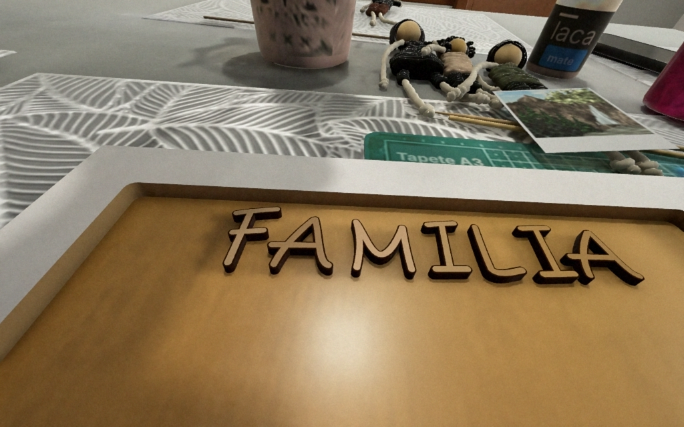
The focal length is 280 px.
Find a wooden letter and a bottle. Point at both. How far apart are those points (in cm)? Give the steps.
Wooden letter: pixel (584, 260), depth ≈ 8.2 cm
Bottle: pixel (559, 37), depth ≈ 23.0 cm
Offset in the image plane ≈ 19.3 cm
Depth offset = 23.0 - 8.2 = 14.8 cm
Distance = √(offset in the image plane² + depth offset²) = √(19.3² + 14.8²) = 24.3 cm
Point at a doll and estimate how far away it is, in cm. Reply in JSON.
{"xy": [404, 33], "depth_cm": 25.9}
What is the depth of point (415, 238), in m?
0.089
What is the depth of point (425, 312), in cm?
7.0
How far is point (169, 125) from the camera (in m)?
0.142
